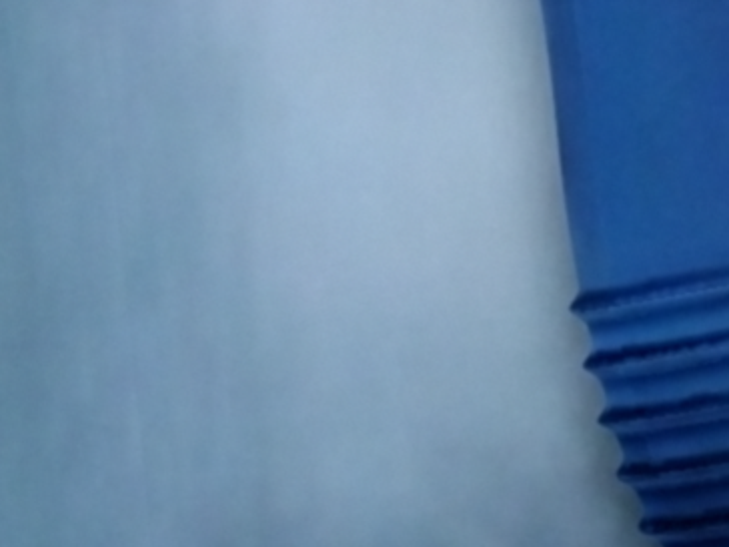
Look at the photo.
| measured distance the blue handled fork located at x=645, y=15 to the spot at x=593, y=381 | 3.6 cm |
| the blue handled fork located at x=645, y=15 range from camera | 11.8 cm |
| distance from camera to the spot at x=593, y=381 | 13.8 cm |
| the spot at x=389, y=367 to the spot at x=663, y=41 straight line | 4.0 cm |
